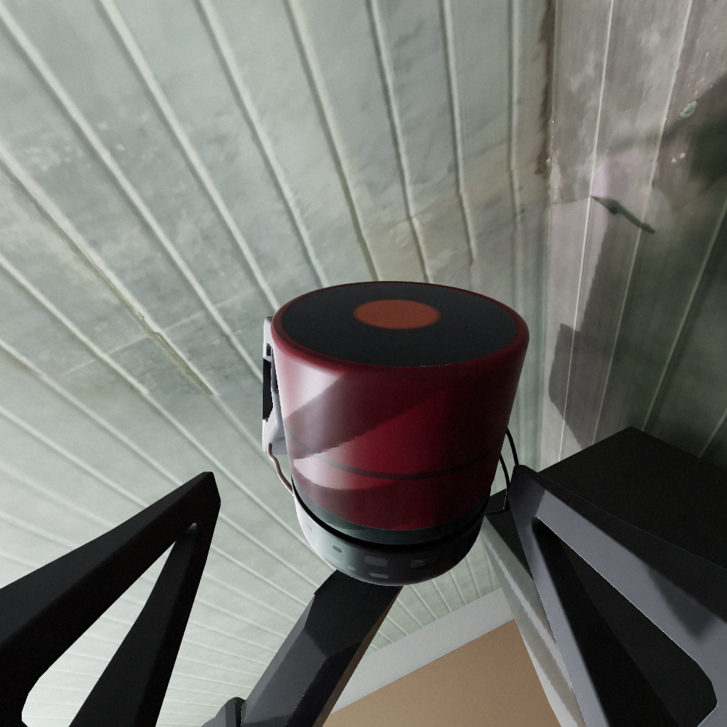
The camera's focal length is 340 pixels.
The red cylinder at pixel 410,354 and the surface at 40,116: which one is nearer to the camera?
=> The red cylinder at pixel 410,354.
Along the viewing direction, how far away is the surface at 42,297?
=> 325 millimeters.
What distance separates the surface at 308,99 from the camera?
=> 303 millimeters.
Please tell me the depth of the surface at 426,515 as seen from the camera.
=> 81 millimeters.
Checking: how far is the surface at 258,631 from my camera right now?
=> 898 millimeters.
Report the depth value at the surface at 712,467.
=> 326 millimeters.
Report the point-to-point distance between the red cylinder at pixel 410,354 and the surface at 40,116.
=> 368 millimeters.
